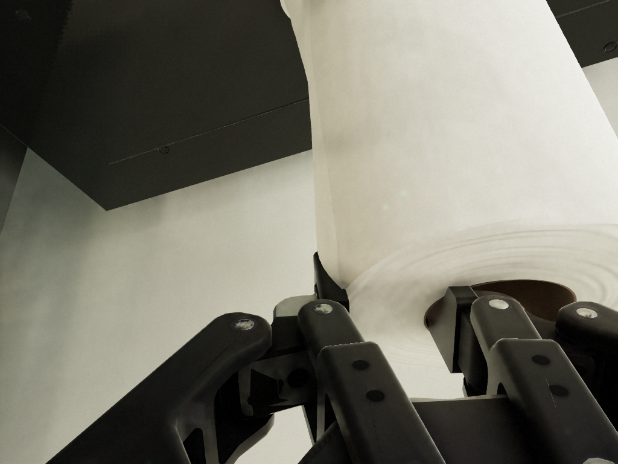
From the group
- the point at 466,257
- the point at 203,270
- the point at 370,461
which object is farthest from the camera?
the point at 203,270

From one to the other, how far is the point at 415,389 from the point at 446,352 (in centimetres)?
32.9

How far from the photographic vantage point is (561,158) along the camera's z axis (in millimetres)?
128

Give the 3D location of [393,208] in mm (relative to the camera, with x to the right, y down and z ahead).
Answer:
(21, -6, 132)

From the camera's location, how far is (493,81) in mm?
143

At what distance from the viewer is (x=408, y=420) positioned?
8.2 centimetres

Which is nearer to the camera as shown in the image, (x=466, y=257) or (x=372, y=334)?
(x=466, y=257)

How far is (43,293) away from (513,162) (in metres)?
0.675

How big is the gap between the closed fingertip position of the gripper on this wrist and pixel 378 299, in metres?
0.027

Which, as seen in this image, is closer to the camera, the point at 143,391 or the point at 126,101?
the point at 143,391

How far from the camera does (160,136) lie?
0.531 metres

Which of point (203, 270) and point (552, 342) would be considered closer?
point (552, 342)

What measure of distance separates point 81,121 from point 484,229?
476mm

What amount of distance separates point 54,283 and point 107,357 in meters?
0.153

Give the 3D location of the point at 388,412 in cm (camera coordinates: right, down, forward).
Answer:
(1.2, 2.8, 8.3)

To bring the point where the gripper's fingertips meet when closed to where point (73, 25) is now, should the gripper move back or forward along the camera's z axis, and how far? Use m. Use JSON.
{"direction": "forward", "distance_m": 0.251}

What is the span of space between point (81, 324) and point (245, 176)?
10.21 inches

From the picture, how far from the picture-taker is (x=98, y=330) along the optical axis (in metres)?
0.611

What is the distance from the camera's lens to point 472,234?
0.394ft

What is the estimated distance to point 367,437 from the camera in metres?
0.078

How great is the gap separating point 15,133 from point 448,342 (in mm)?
507

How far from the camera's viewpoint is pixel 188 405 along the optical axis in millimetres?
94

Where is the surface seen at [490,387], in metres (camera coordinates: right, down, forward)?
(0.037, 0.031, 0.108)

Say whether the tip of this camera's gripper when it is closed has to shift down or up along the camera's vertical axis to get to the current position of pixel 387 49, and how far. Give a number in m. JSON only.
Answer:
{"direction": "up", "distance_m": 0.071}

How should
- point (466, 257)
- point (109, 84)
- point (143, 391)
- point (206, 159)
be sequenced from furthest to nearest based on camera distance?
point (206, 159) → point (109, 84) → point (466, 257) → point (143, 391)

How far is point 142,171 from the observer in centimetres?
57.2

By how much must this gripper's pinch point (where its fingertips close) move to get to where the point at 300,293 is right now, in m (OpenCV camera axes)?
(-0.030, 0.047, 0.368)
